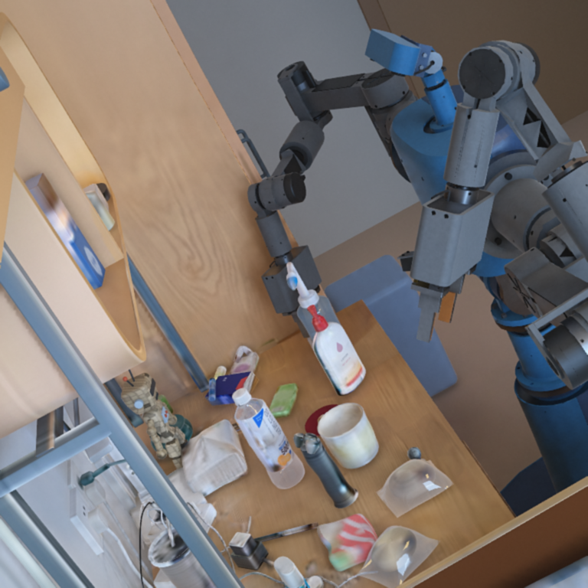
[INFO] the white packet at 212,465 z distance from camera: 1.84 m
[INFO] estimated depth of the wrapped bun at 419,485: 1.58 m
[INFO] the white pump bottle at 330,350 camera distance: 1.88 m
